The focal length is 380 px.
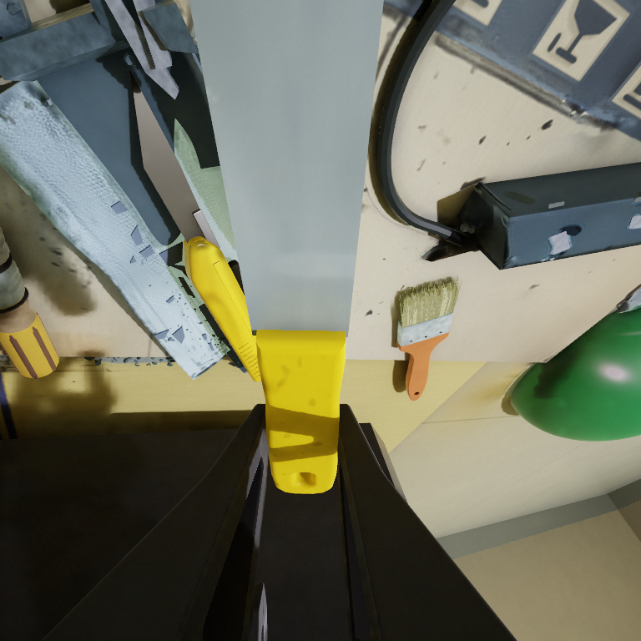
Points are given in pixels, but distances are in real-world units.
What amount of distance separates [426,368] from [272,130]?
1.380ft

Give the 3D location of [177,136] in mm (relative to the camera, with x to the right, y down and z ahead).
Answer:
(-73, -94, 193)

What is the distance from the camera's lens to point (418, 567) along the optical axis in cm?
5.9

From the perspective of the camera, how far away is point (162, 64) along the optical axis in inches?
5.63

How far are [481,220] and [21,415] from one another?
0.423 m

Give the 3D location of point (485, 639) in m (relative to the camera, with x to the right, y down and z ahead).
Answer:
(0.021, 0.042, 0.049)

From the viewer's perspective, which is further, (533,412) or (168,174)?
(533,412)

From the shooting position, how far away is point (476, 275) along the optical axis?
13.76 inches

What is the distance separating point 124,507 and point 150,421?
108 millimetres

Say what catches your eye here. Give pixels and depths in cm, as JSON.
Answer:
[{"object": "yellow handled long knife", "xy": [310, 78], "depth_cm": 4.4}, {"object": "orange handled paint brush", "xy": [419, 313], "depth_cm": 35.3}, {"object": "yellow utility knife", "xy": [199, 241], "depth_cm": 22.2}, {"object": "dark rectangular electrical box", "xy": [537, 232], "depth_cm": 26.1}]

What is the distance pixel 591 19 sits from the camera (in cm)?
20.7

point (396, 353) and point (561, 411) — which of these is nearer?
point (396, 353)

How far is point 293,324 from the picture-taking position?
0.078 meters

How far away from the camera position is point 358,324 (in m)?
0.357

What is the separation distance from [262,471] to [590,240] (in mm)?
301

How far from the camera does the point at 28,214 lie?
8.05 inches

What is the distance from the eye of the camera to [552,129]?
253mm

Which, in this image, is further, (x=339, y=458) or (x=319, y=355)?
(x=339, y=458)
